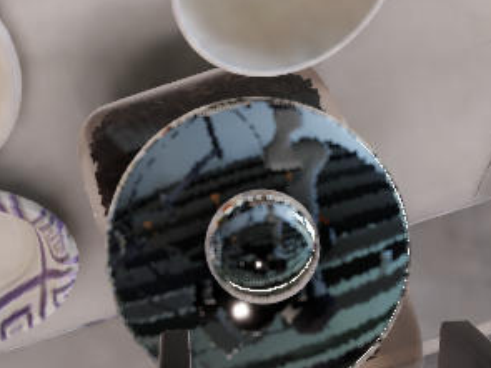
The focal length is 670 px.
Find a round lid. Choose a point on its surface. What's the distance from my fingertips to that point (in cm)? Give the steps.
Where the fingertips would meet: at (310, 350), depth ~ 16.9 cm
Round lid: at (253, 295), depth ~ 24.8 cm
Forward = object depth - fingertip depth = 24.8 - 16.9 = 7.9 cm
Right of the fingertips ~ -0.8 cm
Down from the fingertips ~ -0.3 cm
Straight-line distance = sqrt(forward**2 + right**2 + down**2) = sqrt(7.9**2 + (-0.8)**2 + (-0.3)**2) = 7.9 cm
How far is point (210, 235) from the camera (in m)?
0.251
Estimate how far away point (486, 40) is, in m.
0.433
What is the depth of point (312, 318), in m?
0.268
